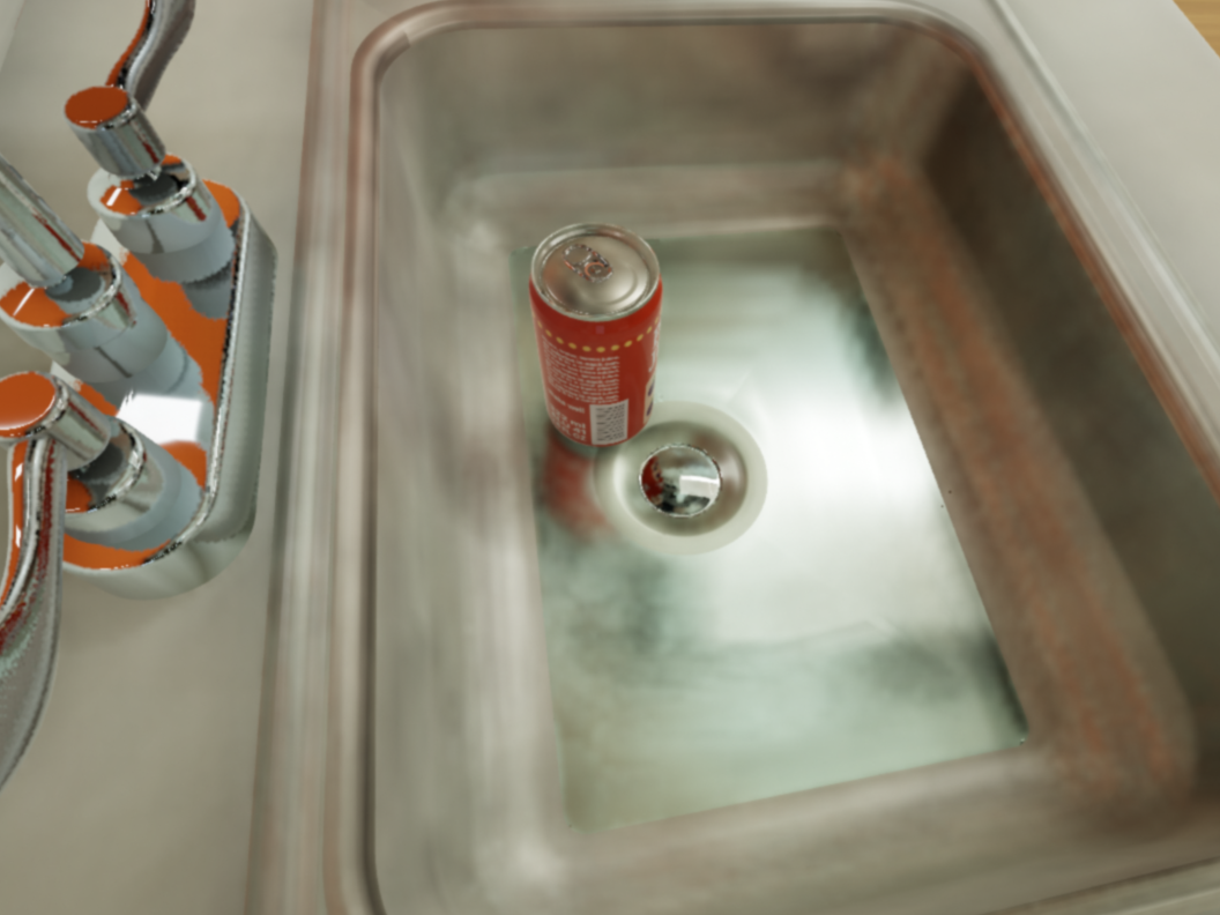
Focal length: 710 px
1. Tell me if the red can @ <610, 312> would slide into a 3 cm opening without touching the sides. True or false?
False.
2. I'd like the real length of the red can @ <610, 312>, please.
It's about 11.0 cm long.
